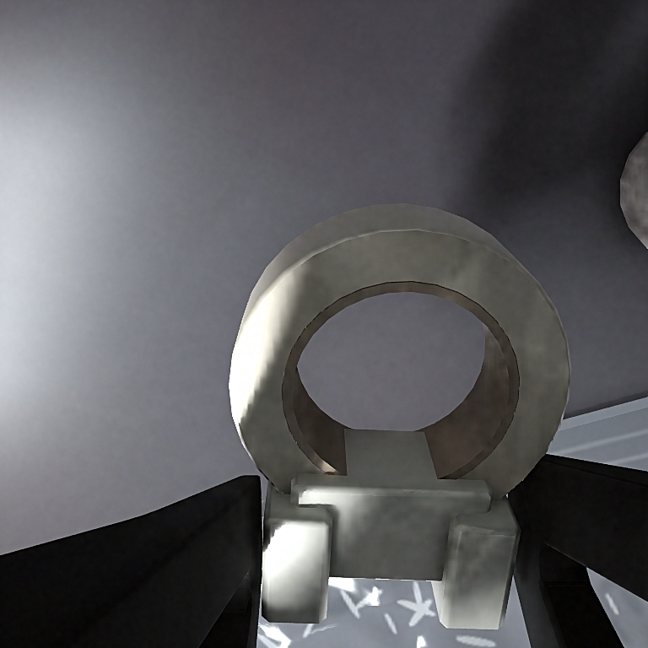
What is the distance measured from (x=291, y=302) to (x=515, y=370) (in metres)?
0.03

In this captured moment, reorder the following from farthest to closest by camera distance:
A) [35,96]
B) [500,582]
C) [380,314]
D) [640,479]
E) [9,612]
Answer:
1. [380,314]
2. [35,96]
3. [500,582]
4. [640,479]
5. [9,612]

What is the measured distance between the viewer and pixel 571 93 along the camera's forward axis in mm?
141

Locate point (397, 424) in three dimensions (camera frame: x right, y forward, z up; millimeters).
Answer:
(18, 171, -25)

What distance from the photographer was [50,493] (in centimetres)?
17.1

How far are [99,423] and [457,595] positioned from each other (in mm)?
107

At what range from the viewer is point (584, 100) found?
0.14 m

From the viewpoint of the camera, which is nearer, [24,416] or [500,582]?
[500,582]

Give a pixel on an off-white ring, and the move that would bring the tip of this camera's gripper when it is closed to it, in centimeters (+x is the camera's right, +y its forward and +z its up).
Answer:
(333,494), offset (-0.7, -1.7, 0.6)

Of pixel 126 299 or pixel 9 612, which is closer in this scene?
pixel 9 612

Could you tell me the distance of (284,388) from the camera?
7.8cm

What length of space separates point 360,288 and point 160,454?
0.362 ft

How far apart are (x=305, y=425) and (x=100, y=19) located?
0.301ft

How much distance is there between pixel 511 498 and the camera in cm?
9.5

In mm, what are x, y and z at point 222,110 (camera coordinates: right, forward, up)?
(-20, 138, 42)

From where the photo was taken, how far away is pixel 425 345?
16.2 cm

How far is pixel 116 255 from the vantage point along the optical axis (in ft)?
0.48

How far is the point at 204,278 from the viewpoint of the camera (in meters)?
0.15
